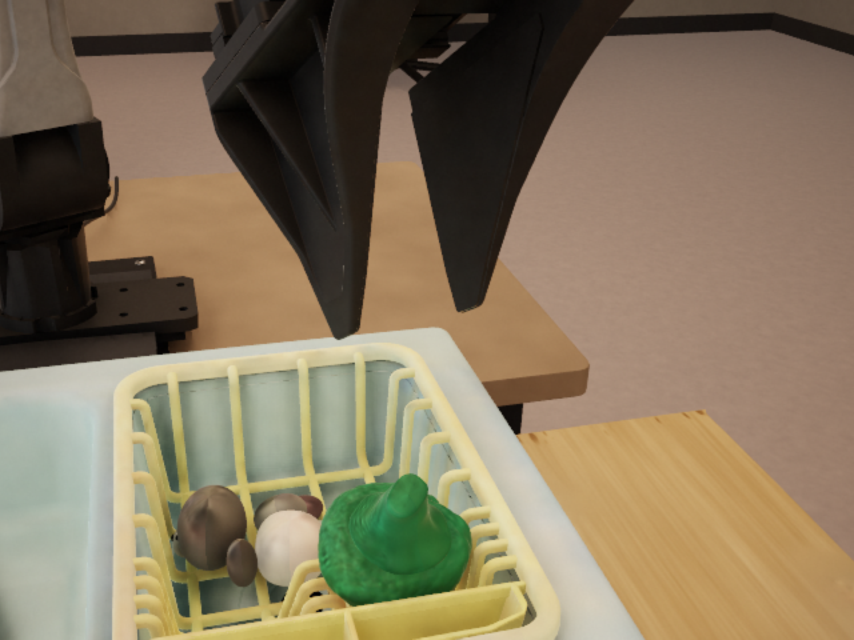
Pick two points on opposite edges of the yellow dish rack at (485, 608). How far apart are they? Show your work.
True size ≈ 13.5 cm
Edge pixels: (113, 491), (499, 491)
Size in pixels = 499 - 113 = 386 px
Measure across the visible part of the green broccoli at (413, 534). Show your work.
True size ≈ 5.0 cm
Edge pixels: (317, 550), (468, 526)
Size in pixels = √((468 - 317)² + (550 - 526)²) = 153 px
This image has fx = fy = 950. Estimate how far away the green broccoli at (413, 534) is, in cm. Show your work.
Distance = focal length · true size / size in pixels = 950 · 5.0 / 153 = 31.0 cm
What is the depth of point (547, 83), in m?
0.267
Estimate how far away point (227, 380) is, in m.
0.416
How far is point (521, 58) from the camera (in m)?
0.267
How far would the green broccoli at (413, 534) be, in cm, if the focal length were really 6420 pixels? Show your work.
Distance = focal length · true size / size in pixels = 6420 · 5.0 / 153 = 209.8 cm
